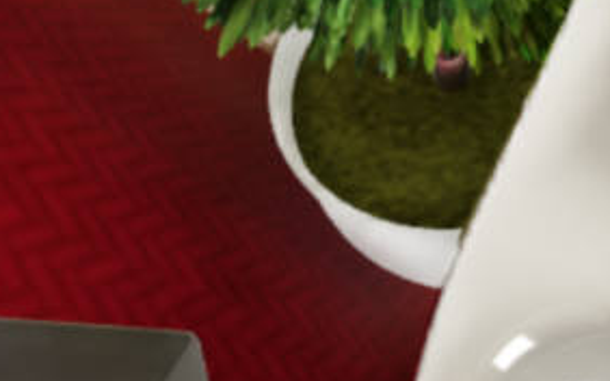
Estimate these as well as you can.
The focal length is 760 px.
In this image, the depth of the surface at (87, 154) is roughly 184 millimetres.
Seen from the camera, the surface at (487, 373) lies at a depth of 213 millimetres.
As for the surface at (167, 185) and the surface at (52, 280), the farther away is the surface at (167, 185).
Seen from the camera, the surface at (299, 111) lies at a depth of 207 millimetres.
